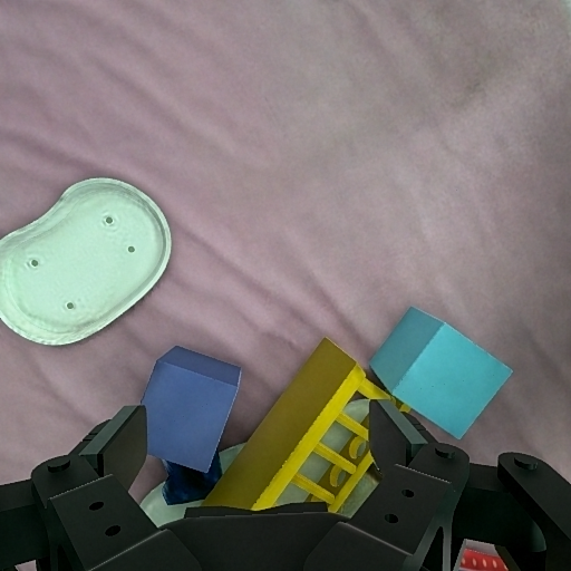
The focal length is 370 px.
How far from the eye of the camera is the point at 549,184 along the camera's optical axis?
34.2 cm

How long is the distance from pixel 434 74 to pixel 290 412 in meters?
0.323

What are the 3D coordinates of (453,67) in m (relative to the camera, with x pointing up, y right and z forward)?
(0.193, 0.149, 0.326)

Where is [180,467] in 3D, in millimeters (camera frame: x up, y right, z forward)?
(-172, -99, 346)

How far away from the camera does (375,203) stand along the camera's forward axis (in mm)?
339

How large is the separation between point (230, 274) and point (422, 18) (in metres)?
0.281

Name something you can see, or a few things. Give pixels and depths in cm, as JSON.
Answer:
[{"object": "yellow plastic rack", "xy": [328, 388], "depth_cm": 29.0}, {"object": "white plastic tray", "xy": [65, 289], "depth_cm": 33.1}, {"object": "purple cube", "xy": [200, 404], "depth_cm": 28.5}, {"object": "light blue cube", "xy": [462, 370], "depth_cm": 28.9}]

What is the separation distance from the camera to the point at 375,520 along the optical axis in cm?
6.7

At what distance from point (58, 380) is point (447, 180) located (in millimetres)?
412

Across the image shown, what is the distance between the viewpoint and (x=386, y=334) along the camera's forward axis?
1.167ft

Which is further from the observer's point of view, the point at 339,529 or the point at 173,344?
the point at 173,344

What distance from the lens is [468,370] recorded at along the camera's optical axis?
0.949 ft

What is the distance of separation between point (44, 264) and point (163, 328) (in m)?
0.118

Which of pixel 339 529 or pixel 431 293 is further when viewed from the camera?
pixel 431 293

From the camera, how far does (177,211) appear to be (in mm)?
334

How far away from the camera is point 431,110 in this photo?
1.082 feet

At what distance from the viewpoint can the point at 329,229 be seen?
0.341 m
